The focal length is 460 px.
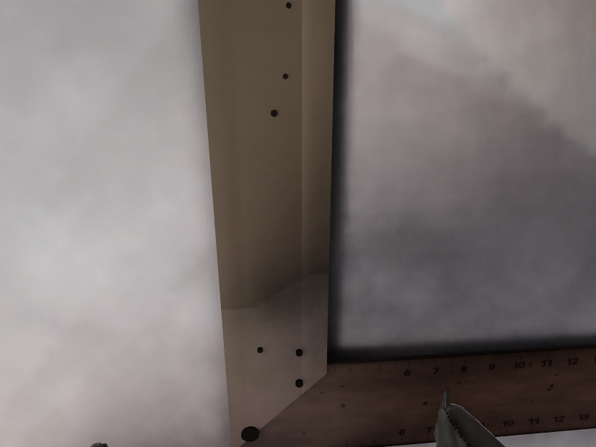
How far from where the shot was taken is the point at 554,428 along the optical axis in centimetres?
16.7

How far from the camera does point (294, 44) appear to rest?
112 mm

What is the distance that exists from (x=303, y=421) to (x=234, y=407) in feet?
0.08

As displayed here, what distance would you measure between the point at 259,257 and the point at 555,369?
113 mm

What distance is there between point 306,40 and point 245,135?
2.8 cm

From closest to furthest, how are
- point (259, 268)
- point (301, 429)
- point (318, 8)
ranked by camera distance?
point (318, 8) → point (259, 268) → point (301, 429)

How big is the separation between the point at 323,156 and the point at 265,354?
0.07 metres

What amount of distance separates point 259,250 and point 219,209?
0.054 feet

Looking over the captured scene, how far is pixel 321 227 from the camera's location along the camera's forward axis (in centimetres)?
13.0

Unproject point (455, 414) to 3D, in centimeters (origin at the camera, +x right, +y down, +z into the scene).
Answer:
(3.3, 4.0, 9.4)

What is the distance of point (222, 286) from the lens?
0.13m

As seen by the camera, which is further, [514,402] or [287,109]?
[514,402]

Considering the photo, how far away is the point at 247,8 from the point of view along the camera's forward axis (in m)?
0.11

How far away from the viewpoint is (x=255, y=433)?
0.506 ft

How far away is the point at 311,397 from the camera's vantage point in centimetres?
15.3

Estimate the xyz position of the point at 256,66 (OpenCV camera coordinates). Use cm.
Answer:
(-1.0, -3.9, 11.3)

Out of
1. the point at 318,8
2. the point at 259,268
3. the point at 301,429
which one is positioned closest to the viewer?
the point at 318,8

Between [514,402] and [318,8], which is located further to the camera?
[514,402]

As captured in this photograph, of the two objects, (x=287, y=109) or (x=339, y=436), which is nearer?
(x=287, y=109)

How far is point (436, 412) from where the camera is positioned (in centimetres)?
16.0

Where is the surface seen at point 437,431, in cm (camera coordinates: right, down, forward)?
(3.2, 4.7, 10.2)

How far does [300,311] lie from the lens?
0.14 metres
